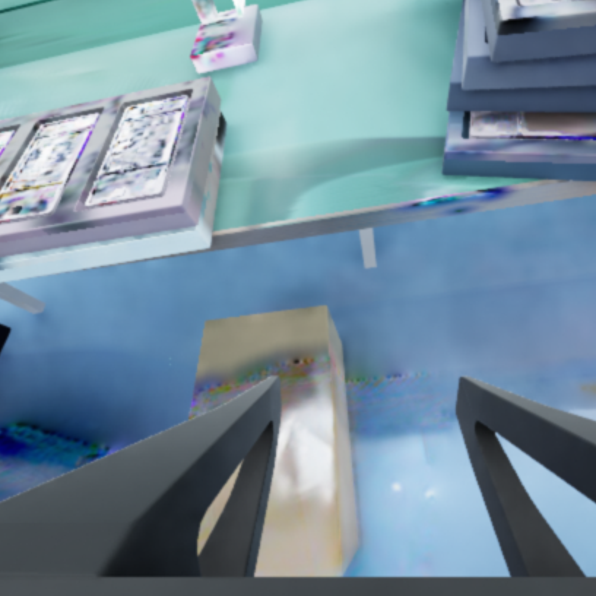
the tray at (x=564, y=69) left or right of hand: Right.
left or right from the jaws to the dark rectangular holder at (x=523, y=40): Right.
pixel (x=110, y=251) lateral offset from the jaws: Left 22.4 cm.
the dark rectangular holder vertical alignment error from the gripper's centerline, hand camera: Up 16.2 cm.
